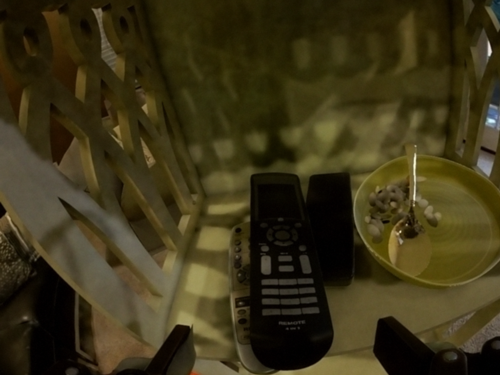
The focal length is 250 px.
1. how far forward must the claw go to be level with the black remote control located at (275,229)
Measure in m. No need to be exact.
0.11 meters
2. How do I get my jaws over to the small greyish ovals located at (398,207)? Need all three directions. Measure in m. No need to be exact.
right: 0.14 meters; up: 0.05 meters; forward: 0.14 meters
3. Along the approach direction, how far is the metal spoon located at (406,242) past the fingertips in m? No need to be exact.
0.11 meters
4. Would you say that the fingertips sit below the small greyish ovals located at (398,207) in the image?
yes
